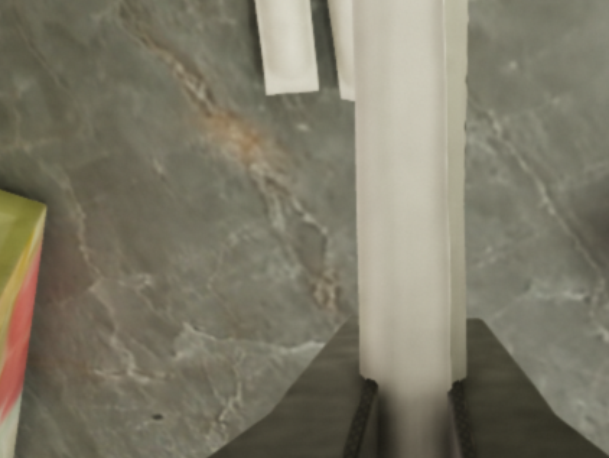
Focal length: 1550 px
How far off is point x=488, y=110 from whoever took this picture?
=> 12.6 inches
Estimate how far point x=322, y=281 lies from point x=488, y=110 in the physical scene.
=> 2.6 inches
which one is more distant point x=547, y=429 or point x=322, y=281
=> Point x=322, y=281
